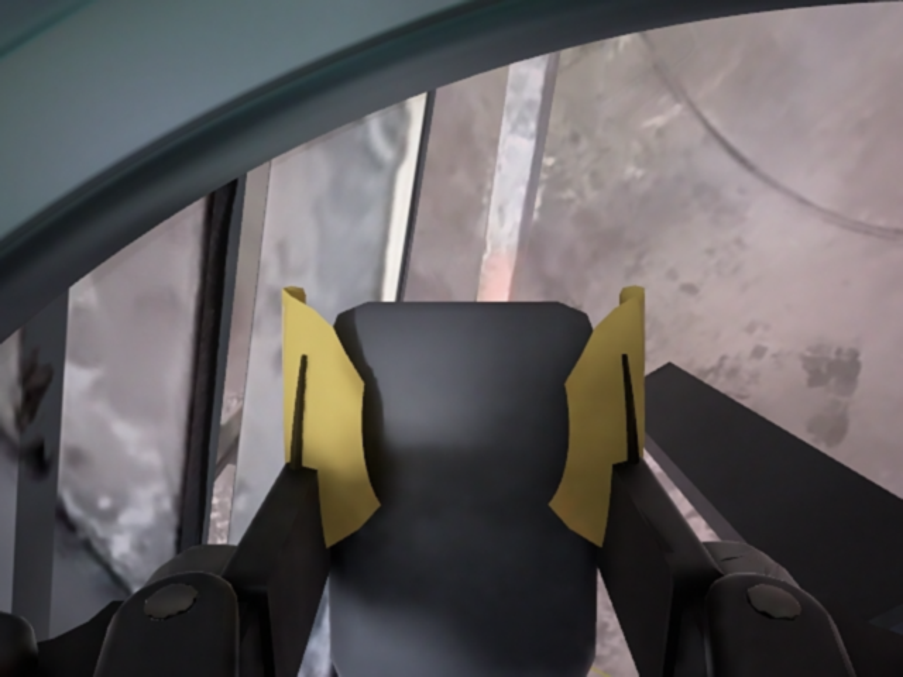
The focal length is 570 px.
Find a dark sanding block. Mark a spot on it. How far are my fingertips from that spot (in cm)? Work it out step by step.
Where the fingertips would meet: pixel (462, 486), depth ≈ 10.9 cm
Dark sanding block: pixel (445, 531), depth ≈ 9.8 cm
Ahead = object depth - fingertip depth = 9.8 - 10.9 = -1.1 cm
Right of the fingertips ≈ -0.3 cm
Down from the fingertips ≈ 0.5 cm
Total distance = sqrt(ahead^2 + right^2 + down^2) = sqrt((-1.1)^2 + (-0.3)^2 + 0.5^2) = 1.2 cm
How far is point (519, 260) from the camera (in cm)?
60.7
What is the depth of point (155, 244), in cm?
21.5
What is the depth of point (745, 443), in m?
0.743
